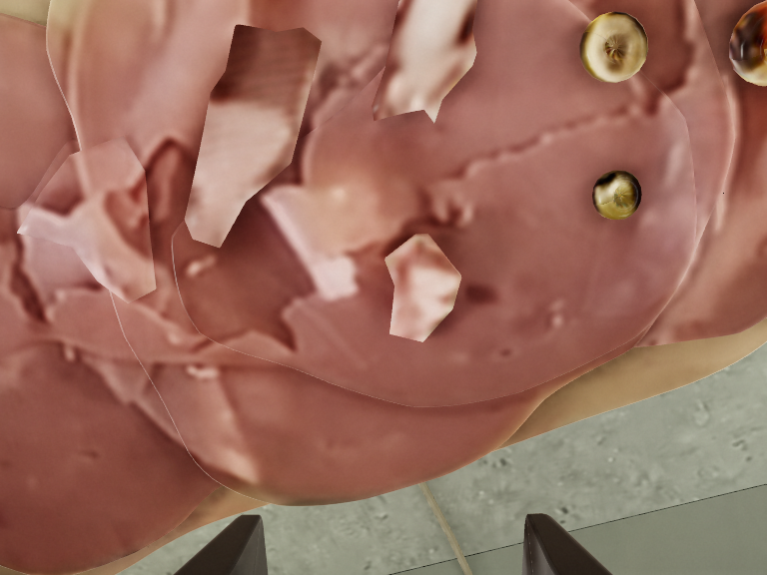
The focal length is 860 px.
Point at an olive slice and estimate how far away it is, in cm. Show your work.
Location: (617, 39)
Opposite edges: (613, 11), (613, 82)
Apparent size = 82 - 11 = 71 px
Real size ≈ 1.5 cm
Depth = focal length * real size / apparent size = 860 * 1.5 / 71 = 18.2 cm
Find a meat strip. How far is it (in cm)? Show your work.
Location: (425, 70)
Opposite edges: (388, 50), (467, 71)
Apparent size = sqrt((467 - 388)^2 + (71 - 50)^2) = 82 px
Real size ≈ 1.8 cm
Depth = focal length * real size / apparent size = 860 * 1.8 / 82 = 18.9 cm
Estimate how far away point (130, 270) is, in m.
0.214
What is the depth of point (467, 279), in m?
0.210
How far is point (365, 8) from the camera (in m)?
0.190
